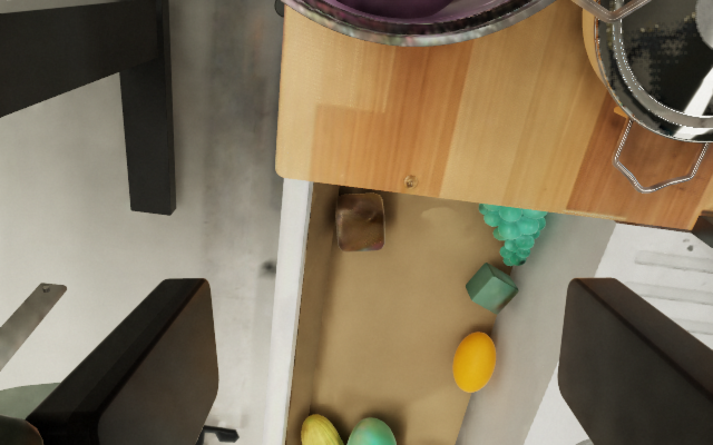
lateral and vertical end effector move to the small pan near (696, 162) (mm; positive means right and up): 128, 11
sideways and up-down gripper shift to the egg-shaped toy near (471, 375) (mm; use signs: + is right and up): 78, -164
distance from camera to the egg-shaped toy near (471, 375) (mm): 359
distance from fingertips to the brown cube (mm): 210
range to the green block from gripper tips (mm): 265
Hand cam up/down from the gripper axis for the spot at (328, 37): up
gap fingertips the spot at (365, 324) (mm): 290
